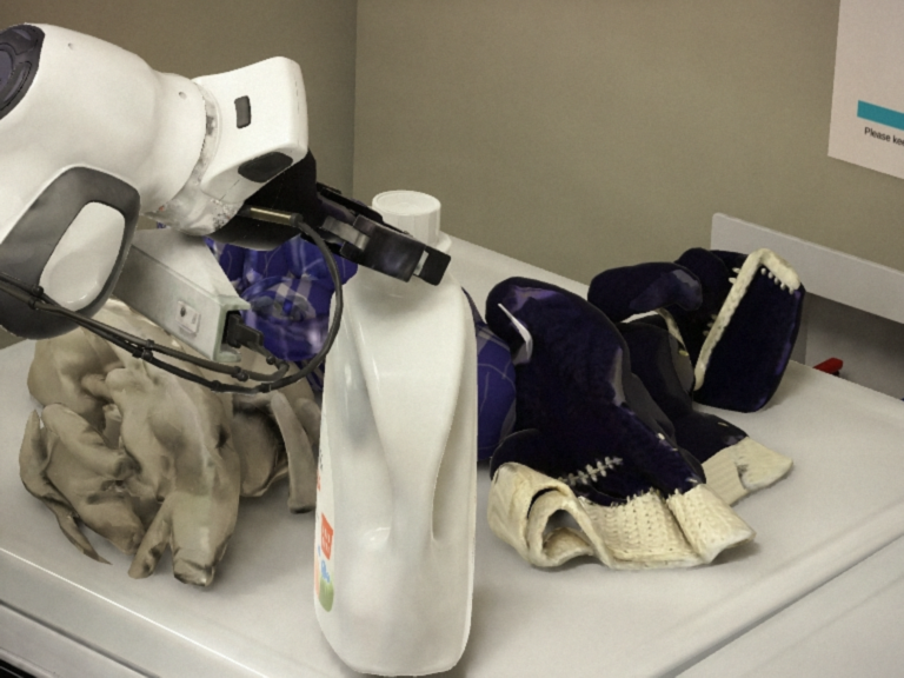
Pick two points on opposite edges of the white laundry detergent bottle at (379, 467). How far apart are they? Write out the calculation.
Real span ~ 10.7 cm
Edge pixels: (318, 466), (476, 471)
Span in pixels = sqrt((476 - 318)**2 + (471 - 466)**2) = 158 px
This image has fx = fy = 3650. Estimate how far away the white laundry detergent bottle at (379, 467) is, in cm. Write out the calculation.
Distance from the camera = focal length * real span / span in pixels = 3650 * 10.7 / 158 = 247.2 cm
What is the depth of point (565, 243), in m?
3.169
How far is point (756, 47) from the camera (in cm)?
296.7
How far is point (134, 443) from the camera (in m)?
2.547
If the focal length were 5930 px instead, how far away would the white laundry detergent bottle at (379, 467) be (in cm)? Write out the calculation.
Distance from the camera = focal length * real span / span in pixels = 5930 * 10.7 / 158 = 401.6 cm
